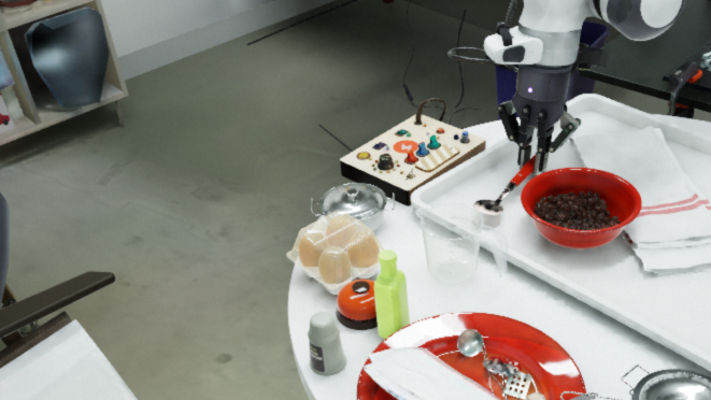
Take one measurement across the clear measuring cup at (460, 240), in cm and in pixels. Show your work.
True span ≈ 10.5 cm
Edge pixels: (424, 246), (505, 235)
Span in the image = sqrt((505 - 424)^2 + (246 - 235)^2) = 82 px
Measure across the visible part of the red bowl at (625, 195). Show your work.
True span ≈ 15.6 cm
Edge pixels: (524, 208), (640, 208)
Span in the image = 640 - 524 = 116 px
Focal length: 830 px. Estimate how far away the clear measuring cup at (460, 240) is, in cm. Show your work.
Depth = focal length * true span / span in the image = 830 * 10.5 / 82 = 106.3 cm
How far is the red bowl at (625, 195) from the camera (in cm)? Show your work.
Depth = focal length * true span / span in the image = 830 * 15.6 / 116 = 111.6 cm
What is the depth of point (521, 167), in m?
1.28
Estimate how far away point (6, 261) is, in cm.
170.1
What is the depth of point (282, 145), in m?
2.90
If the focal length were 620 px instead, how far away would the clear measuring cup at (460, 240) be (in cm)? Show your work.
Depth = focal length * true span / span in the image = 620 * 10.5 / 82 = 79.4 cm
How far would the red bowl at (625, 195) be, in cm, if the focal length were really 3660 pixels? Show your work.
Depth = focal length * true span / span in the image = 3660 * 15.6 / 116 = 492.2 cm
